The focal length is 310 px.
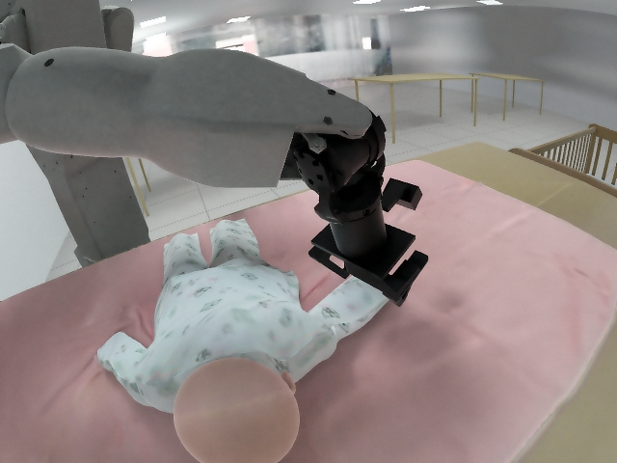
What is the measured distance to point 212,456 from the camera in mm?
168

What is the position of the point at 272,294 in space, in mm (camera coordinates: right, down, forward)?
(-46, 80, 380)

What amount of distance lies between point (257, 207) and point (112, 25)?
68.0 cm

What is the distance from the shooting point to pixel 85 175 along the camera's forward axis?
2.000 feet

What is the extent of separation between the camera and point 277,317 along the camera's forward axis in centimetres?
30.8

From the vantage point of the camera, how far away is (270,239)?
1.878ft

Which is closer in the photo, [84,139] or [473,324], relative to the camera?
[84,139]

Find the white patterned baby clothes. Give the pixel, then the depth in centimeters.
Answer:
[224, 395], 18.2 centimeters

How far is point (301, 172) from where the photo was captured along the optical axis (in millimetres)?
260

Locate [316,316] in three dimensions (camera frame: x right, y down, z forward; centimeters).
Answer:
(0.9, 9.8, 34.1)

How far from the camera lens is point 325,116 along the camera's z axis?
0.684 ft

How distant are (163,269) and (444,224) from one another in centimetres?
54.1

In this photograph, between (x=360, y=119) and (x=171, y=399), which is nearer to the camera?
(x=360, y=119)

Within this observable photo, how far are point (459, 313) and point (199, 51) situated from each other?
0.416m

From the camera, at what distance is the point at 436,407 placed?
261 millimetres

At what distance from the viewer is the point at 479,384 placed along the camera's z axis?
27.1 centimetres

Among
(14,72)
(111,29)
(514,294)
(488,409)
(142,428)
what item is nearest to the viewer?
(14,72)

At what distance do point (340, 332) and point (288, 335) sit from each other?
0.069 m

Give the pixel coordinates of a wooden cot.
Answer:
(568, 170)
